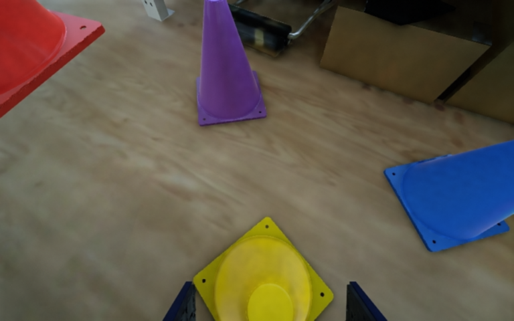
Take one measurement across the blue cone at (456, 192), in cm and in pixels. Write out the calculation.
Physical size: about 12.6 cm
Edges: (448, 154), (468, 242)
Apparent size = sqrt((468 - 448)^2 + (242 - 154)^2) = 90 px
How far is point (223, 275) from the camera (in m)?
0.21
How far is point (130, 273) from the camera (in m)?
0.27
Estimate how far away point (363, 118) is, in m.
0.39
